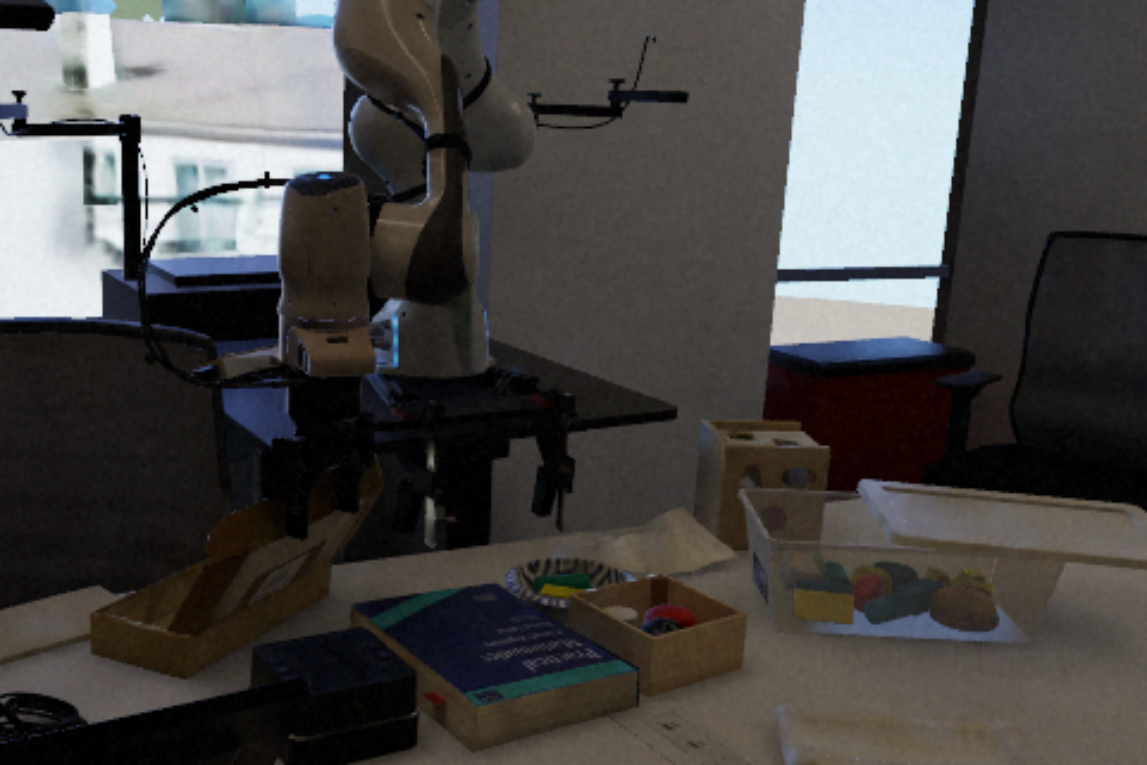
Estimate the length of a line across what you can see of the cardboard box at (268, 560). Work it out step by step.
True size ≈ 33.5 cm
Edge pixels: (105, 657), (378, 496)
Apparent size = √((378 − 105)² + (657 − 496)²) = 317 px
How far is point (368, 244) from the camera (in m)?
1.19
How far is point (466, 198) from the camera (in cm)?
126.3
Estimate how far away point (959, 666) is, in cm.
133.9
